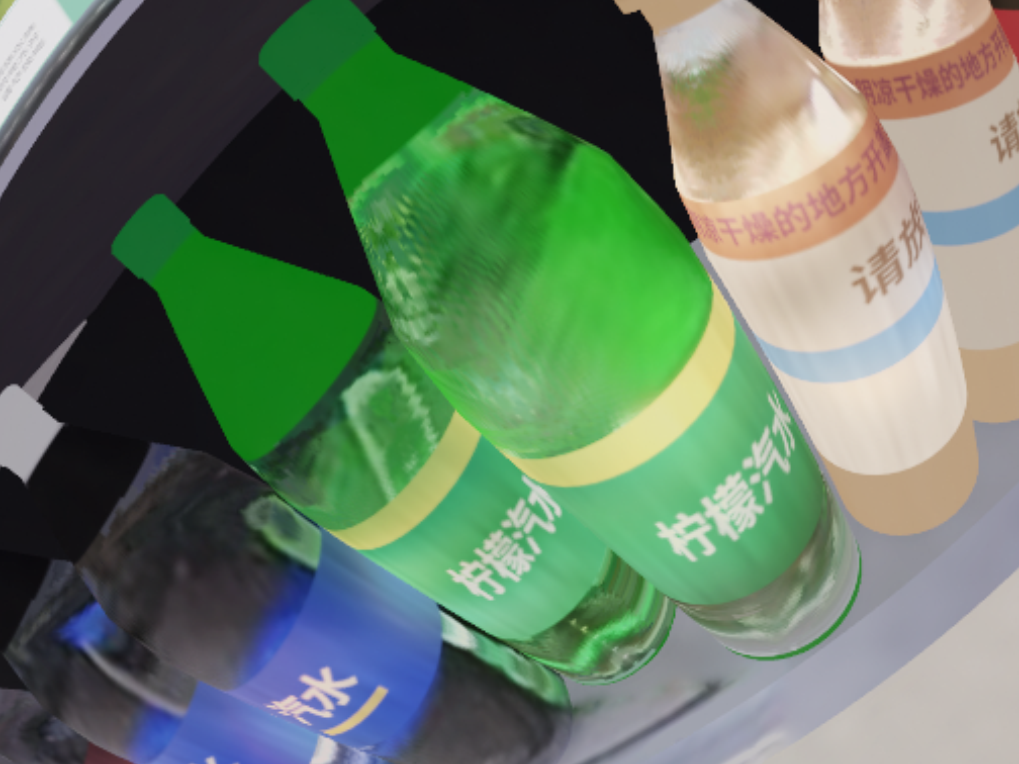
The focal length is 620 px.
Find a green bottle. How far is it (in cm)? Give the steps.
Location: (643, 451)
Edge pixels: (465, 420), (669, 216)
Apparent size = √((669 - 465)² + (420 - 216)²) = 288 px
Physical size ≈ 8.5 cm
Distance from the camera = focal length · physical size / apparent size = 620 · 8.5 / 288 = 18.3 cm
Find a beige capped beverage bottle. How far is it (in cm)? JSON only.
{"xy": [898, 449], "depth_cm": 23.1}
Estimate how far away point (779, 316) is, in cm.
20.2
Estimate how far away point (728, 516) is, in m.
0.201
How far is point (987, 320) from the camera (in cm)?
22.9
